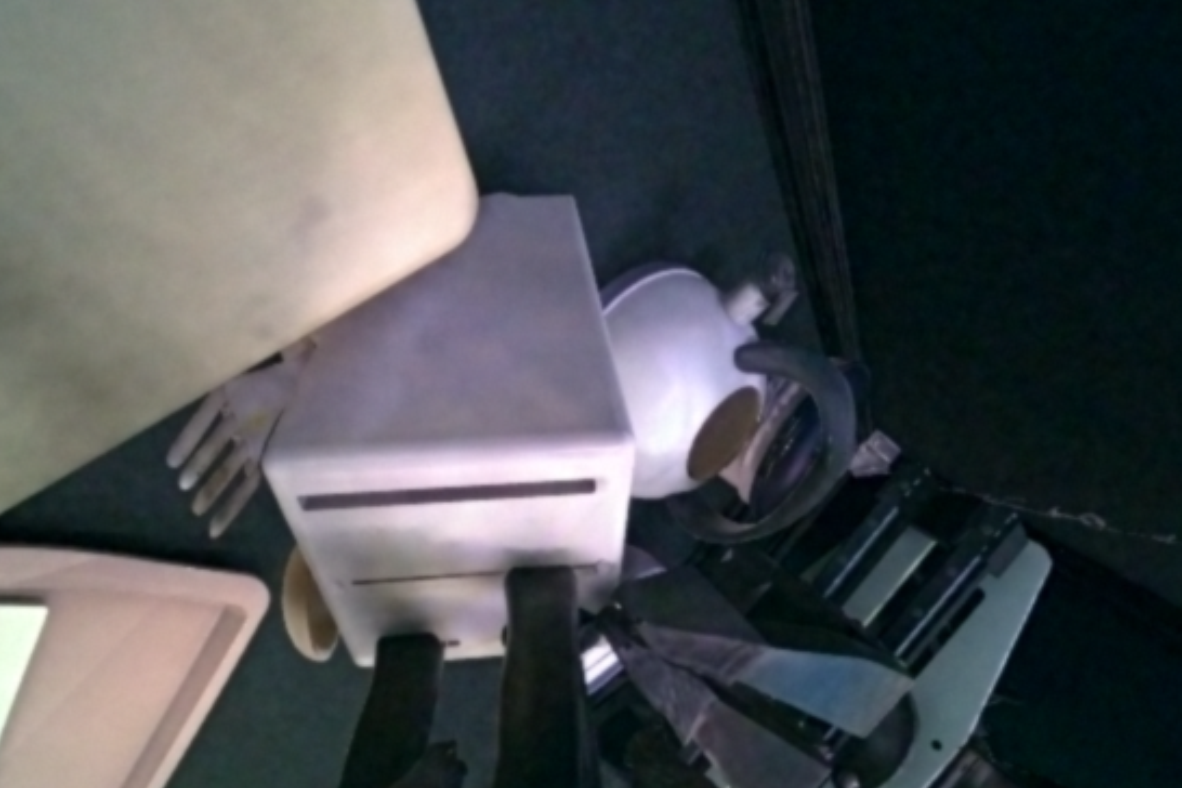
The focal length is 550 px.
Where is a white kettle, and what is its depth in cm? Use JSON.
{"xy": [672, 345], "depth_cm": 24.0}
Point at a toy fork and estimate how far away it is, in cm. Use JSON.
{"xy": [247, 408], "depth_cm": 11.1}
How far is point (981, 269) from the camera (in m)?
0.295
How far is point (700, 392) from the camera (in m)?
0.242
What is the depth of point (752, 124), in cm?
26.9
